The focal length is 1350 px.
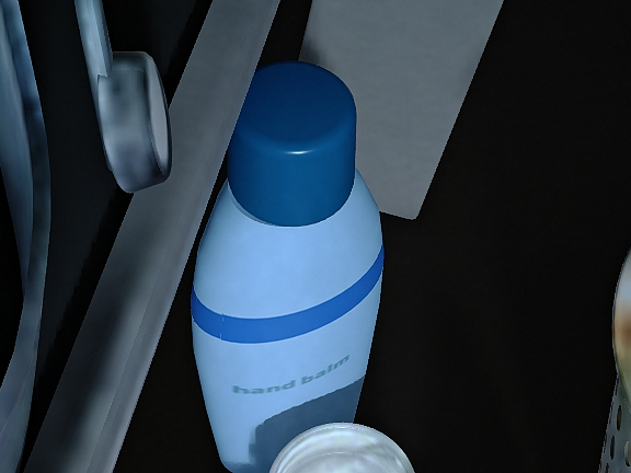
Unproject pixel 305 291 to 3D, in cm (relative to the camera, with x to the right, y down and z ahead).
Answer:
(-0.2, 1.3, 31.6)

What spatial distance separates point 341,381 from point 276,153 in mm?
100

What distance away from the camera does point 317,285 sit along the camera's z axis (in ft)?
1.036

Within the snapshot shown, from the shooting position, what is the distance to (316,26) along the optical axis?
396 millimetres

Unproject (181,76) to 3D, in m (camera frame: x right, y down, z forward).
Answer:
(-0.025, -0.030, 0.251)

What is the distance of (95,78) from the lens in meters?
0.201

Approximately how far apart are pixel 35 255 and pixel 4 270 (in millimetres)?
41

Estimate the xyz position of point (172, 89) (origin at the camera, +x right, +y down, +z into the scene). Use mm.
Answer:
(-26, -27, 248)

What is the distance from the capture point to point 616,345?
0.827ft

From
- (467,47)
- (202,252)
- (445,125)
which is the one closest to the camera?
(202,252)

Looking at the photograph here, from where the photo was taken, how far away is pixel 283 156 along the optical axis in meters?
0.279

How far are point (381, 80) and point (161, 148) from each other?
210 millimetres

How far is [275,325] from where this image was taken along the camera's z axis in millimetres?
323

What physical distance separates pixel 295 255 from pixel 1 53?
113 mm

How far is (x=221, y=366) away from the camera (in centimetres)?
33.7

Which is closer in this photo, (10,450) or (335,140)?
(10,450)

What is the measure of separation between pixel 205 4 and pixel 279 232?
0.060 metres

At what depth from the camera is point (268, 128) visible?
0.281 m

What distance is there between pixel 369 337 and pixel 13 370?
0.200 m

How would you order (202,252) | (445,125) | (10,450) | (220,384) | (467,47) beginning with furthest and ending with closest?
(445,125) > (467,47) > (220,384) > (202,252) > (10,450)

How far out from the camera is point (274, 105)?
28.4cm

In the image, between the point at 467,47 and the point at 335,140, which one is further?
the point at 467,47

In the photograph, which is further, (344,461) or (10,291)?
(344,461)
